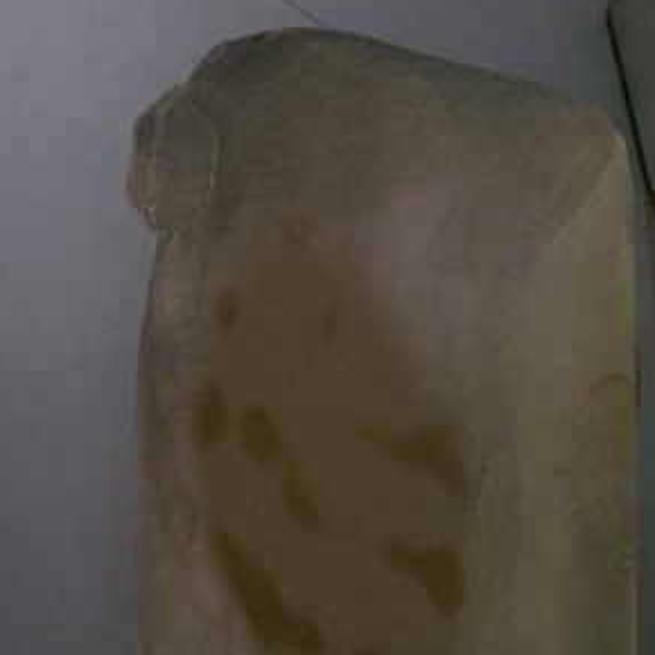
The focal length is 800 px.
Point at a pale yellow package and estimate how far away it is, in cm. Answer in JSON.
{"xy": [378, 391], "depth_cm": 11.9}
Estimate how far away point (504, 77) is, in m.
0.137
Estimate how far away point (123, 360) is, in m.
0.179
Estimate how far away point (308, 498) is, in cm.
12.2
